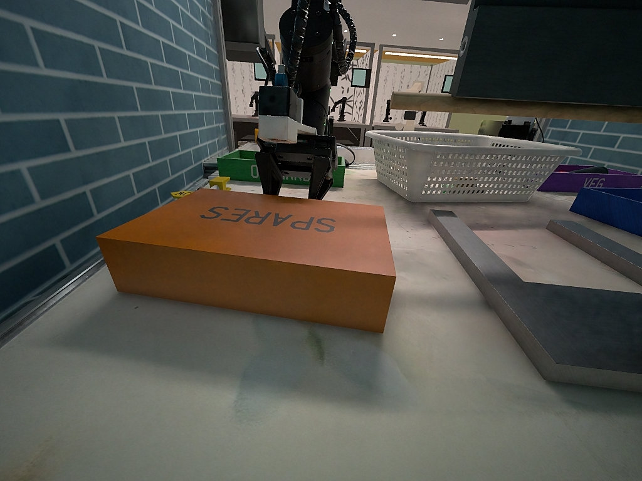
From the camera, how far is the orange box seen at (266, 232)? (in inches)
roughly 8.2 inches
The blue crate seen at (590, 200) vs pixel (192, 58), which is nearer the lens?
the blue crate seen at (590, 200)
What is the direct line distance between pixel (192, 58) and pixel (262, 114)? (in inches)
roughly 22.1 inches
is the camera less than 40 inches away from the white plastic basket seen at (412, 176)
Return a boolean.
true
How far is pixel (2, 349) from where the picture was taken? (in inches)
roughly 6.3 inches
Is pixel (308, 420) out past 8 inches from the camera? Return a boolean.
false
